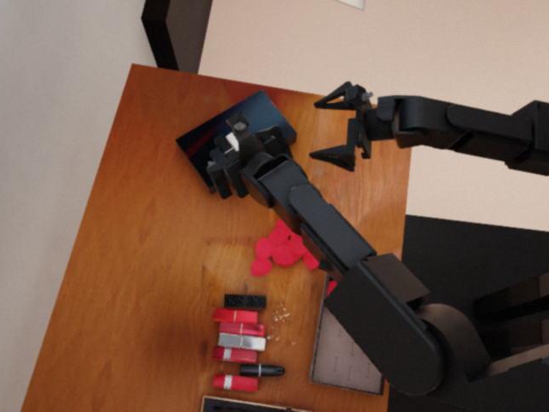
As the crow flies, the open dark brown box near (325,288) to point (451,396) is 32.5 cm.
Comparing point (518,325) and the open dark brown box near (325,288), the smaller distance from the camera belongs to the open dark brown box near (325,288).
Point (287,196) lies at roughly 73.7 cm from the camera.
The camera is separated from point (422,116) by 81.0 cm.
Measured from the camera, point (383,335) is 60.5 cm away.
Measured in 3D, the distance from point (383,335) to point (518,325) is 68.7 cm.
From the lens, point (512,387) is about 53.0 cm away.
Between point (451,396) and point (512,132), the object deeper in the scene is point (512,132).
